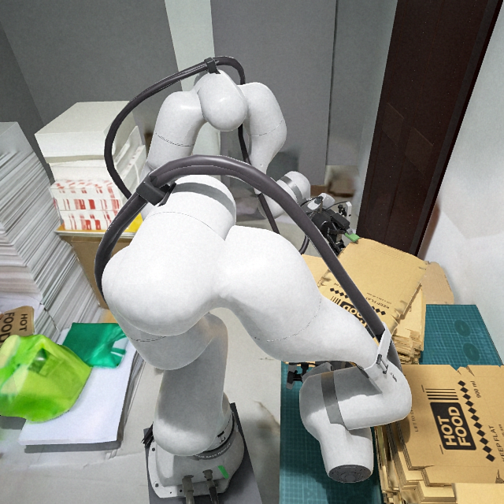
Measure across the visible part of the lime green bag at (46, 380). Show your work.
Physical span ≈ 33.3 cm
Opposite edges: (46, 336), (46, 420)
Apparent span = 420 - 336 = 84 px
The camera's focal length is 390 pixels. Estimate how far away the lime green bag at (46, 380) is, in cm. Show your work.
Distance = focal length * physical span / apparent span = 390 * 33.3 / 84 = 154.6 cm
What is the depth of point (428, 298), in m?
1.343
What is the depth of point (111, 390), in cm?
166.4
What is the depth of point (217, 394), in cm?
65.5
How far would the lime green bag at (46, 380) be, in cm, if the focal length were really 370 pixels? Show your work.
Distance = focal length * physical span / apparent span = 370 * 33.3 / 84 = 146.7 cm
